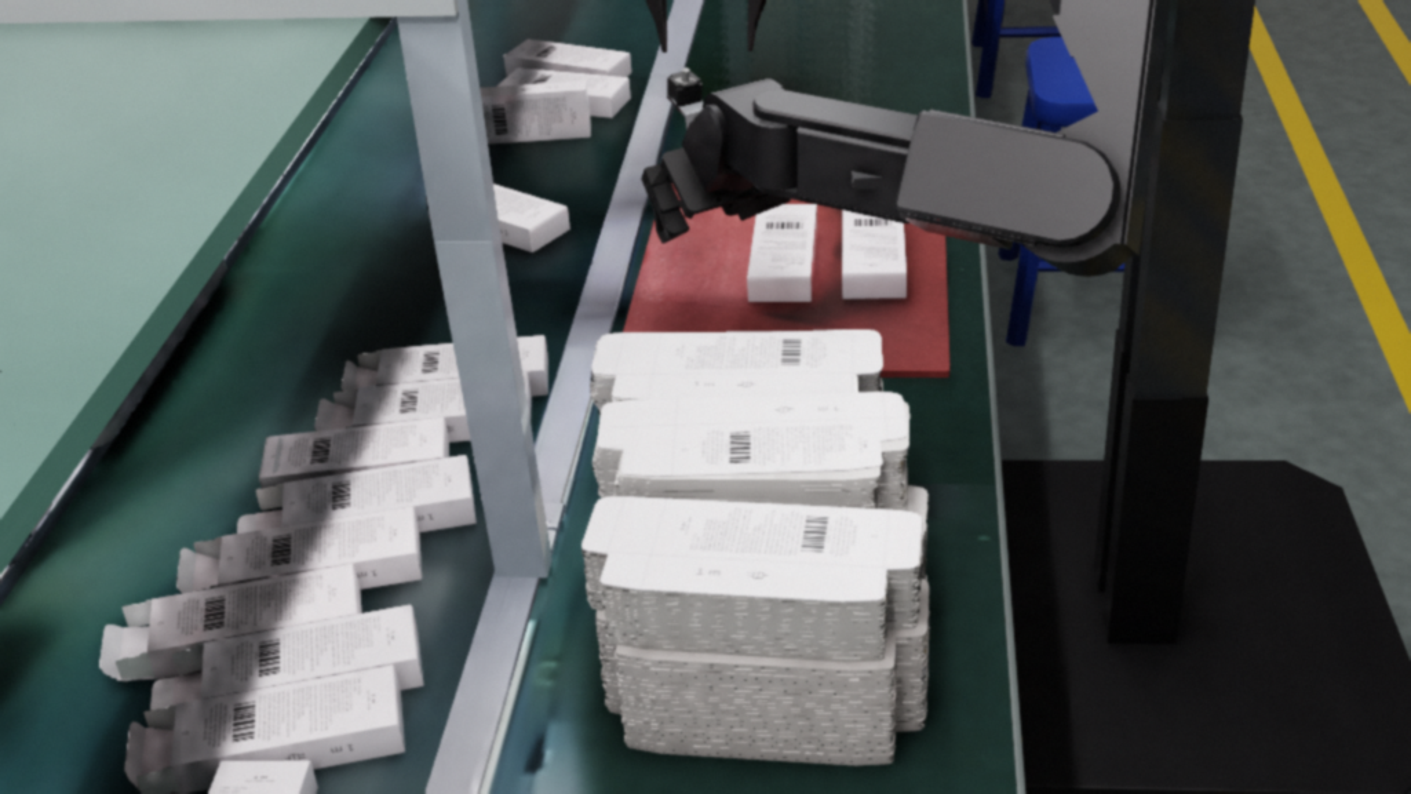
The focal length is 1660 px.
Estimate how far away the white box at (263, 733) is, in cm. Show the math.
Real size: about 19.4 cm
Edge pixels: (125, 758), (402, 708)
Apparent size = sqrt((402 - 125)^2 + (758 - 708)^2) = 281 px
Depth = focal length * real size / apparent size = 1660 * 19.4 / 281 = 114.6 cm
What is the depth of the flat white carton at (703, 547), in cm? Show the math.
Real size: about 22.6 cm
Edge pixels: (582, 541), (918, 558)
Apparent size = sqrt((918 - 582)^2 + (558 - 541)^2) = 336 px
Depth = focal length * real size / apparent size = 1660 * 22.6 / 336 = 111.7 cm
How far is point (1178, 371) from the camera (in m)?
1.760
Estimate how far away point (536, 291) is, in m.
1.708
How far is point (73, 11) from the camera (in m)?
1.069
